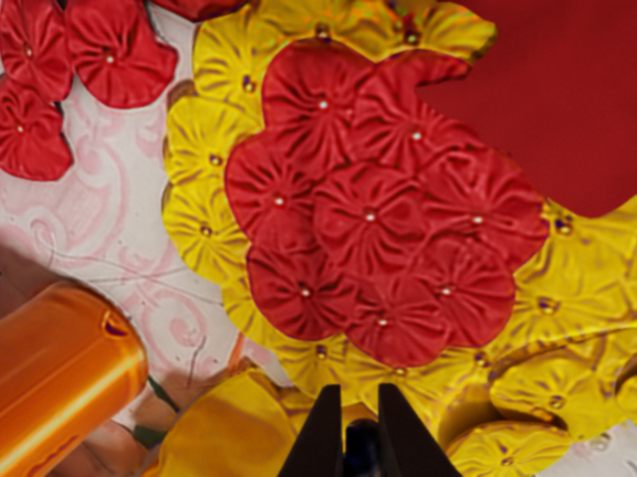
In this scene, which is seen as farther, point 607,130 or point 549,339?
point 549,339

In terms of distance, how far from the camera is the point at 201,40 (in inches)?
9.77

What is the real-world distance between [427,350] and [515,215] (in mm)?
75

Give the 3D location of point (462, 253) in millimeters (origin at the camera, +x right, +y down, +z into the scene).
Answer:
(57, 6, 237)

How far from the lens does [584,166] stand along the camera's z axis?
0.634ft

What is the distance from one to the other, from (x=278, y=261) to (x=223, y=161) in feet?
0.166

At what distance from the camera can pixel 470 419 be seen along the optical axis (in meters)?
0.264

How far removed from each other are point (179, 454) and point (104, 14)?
0.219 meters

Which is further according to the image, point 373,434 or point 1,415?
point 1,415

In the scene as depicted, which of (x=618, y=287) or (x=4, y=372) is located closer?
(x=618, y=287)

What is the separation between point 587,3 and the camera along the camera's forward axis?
168 millimetres

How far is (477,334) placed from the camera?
248 mm

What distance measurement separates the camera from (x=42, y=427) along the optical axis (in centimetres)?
30.1

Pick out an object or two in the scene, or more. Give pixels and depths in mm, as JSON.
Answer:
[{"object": "small red rosette", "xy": [19, 148], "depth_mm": 318}]

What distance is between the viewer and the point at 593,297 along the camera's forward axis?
22.2 cm

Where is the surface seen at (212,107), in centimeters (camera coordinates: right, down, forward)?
(-4.5, -5.6, 26.1)

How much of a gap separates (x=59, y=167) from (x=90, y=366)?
0.105 m

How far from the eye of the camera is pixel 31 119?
309 millimetres
